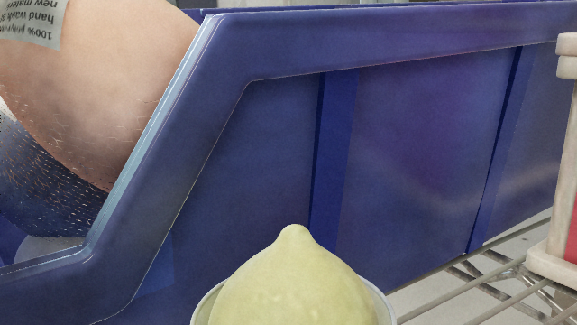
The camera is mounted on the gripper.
The 3D distance between the spot at <54, 308> and the spot at <366, 79> comes to 11.8 cm.
The photo places the spot at <54, 308> at a depth of 11.4 cm.
Out of the spot at <519, 43> and the spot at <289, 196>, the one further from the camera is the spot at <519, 43>.
